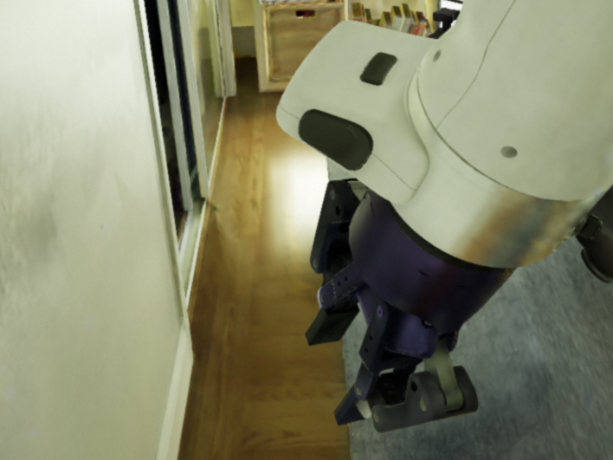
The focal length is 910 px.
depth of the point at 414,388
Report lengths in cm. Just the number.
43
From where this photo was taken, how far away is the point at 97,268 (cm)? Just the number.
143
Which has the larger distance to the camera, the point at 256,384 or the point at 30,225?
point at 256,384
depth of the point at 117,230
Report lengths in cm. Just the number.
158
What's the range from the camera to the point at 261,369 (cm)? Just the number.
225
What is the Euclidean distance between the point at 117,230 and the point at 500,354 (cm)? Just the number.
109
Straight-line distance, the point at 256,384 to the point at 30,225 (cm)? Just the number.
117
How far away does the point at 500,354 sit from the point where this was shot (cm)? Just the number.
224
